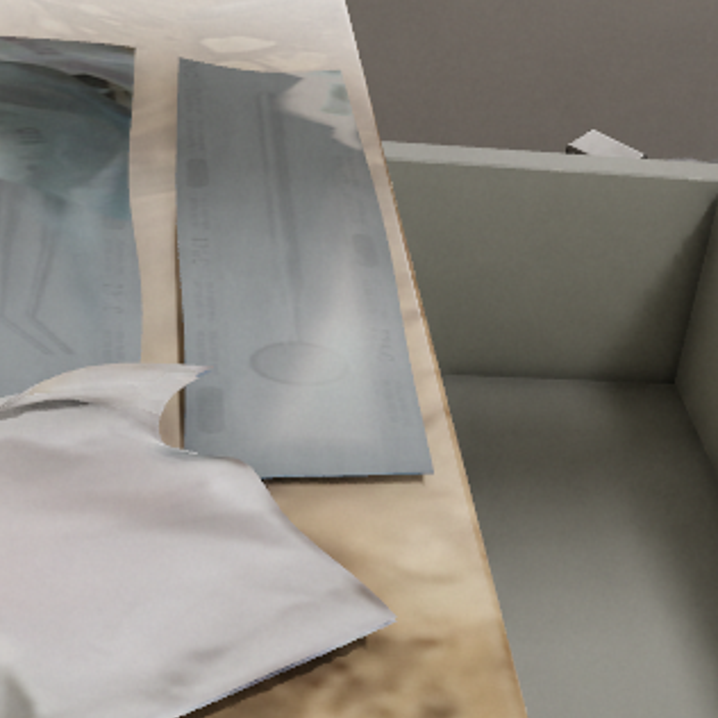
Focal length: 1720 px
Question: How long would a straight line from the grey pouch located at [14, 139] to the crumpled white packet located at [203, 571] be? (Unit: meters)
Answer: ~0.203 meters.

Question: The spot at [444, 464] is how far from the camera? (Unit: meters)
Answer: ~0.380 meters.

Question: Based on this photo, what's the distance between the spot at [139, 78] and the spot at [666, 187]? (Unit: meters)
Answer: ~0.281 meters.

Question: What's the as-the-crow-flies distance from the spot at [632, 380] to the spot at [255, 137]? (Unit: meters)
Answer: ~0.333 meters.

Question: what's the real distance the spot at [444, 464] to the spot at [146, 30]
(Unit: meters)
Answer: ~0.256 meters.

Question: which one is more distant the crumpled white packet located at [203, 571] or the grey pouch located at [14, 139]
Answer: The grey pouch.

